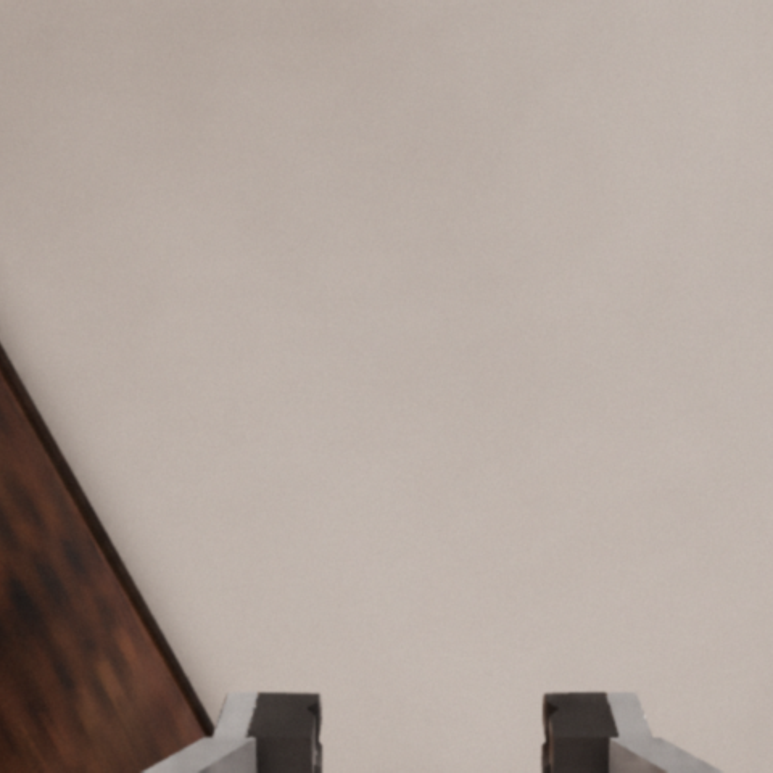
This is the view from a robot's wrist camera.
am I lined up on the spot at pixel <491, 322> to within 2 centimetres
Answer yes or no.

No

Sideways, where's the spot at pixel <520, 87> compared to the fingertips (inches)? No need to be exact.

It comes to 1 inch to the right.

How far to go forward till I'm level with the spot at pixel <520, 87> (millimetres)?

183 millimetres.

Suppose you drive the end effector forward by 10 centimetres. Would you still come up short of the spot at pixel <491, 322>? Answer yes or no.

Yes

